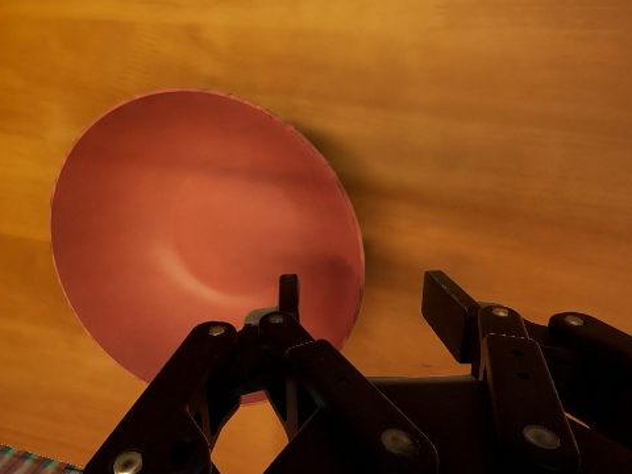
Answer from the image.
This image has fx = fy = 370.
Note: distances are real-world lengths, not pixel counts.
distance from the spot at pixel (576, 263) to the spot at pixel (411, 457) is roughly 20.8 cm
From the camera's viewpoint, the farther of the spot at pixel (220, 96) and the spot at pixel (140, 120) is the spot at pixel (140, 120).
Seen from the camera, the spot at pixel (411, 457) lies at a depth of 6.5 cm.
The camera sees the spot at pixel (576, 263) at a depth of 22.7 cm.
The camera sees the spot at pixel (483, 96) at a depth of 20.8 cm.
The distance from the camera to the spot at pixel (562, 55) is 19.9 cm.
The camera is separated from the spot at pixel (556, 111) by 20.6 cm.
